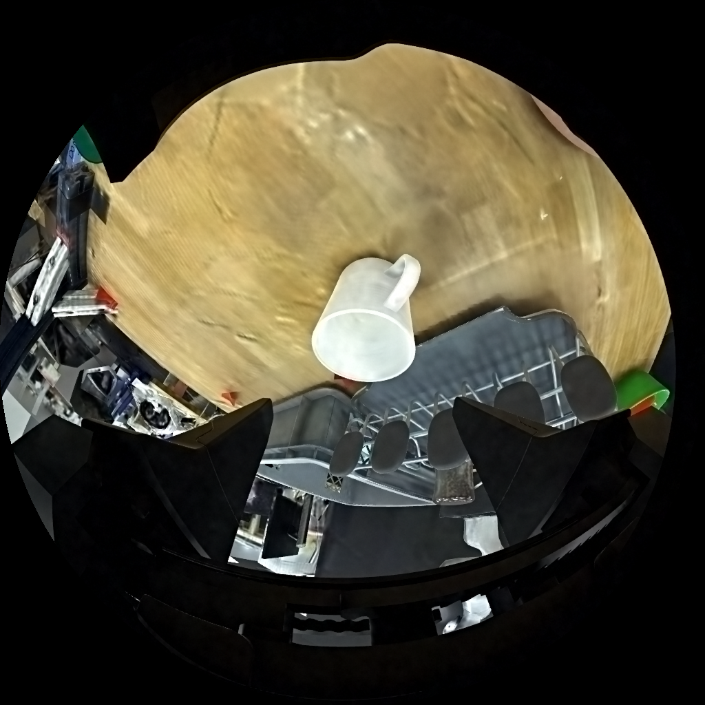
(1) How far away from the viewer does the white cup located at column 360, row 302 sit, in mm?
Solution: ~147 mm.
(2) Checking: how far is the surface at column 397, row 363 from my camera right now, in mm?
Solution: ~186 mm.
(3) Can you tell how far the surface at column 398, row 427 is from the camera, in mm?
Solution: ~228 mm.
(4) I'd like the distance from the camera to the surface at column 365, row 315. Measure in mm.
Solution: ~240 mm.
